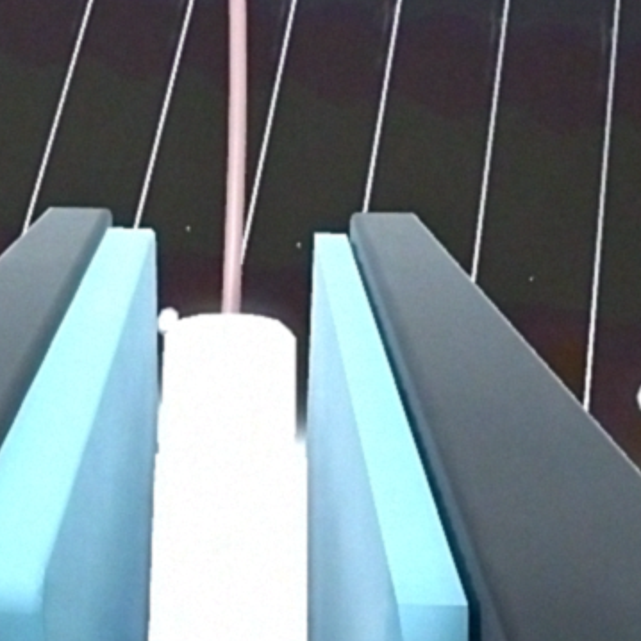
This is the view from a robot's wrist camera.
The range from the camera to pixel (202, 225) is 4.6 in.
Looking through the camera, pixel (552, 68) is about 4.9 in away.
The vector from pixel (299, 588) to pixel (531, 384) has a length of 1.2 in.
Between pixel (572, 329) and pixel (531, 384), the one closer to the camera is pixel (531, 384).
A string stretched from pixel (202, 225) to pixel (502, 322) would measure 3.0 in.
